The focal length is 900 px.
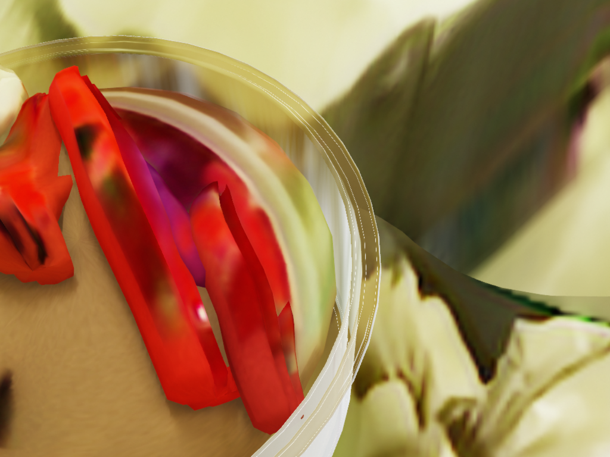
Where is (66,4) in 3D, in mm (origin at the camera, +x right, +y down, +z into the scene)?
(-98, -92, 371)

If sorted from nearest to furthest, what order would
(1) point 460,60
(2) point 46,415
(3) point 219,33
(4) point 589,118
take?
(2) point 46,415
(4) point 589,118
(1) point 460,60
(3) point 219,33

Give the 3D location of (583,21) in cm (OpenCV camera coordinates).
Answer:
(9.6, -7.1, 31.1)

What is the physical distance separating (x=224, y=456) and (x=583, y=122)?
0.166 m

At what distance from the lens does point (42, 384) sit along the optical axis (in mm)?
227

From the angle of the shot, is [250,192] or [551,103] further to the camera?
[551,103]

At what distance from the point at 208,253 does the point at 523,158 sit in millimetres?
126

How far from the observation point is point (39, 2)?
373mm

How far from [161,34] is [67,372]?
0.571 ft

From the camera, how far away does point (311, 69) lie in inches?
13.74

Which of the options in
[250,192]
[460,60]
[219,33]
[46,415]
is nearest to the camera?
[46,415]

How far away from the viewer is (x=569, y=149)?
0.304 metres

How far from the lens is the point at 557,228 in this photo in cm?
30.4

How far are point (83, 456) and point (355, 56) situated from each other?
19.0 cm

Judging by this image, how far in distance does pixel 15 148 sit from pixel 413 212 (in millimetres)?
139

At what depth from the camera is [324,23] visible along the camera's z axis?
354mm

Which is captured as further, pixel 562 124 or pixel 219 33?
pixel 219 33

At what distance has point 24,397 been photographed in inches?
8.90

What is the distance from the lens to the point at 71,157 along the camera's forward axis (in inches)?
9.55

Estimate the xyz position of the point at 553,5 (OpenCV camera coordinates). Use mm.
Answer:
(87, -78, 317)

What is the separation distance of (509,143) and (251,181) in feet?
0.328

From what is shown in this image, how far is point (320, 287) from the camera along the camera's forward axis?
0.251m
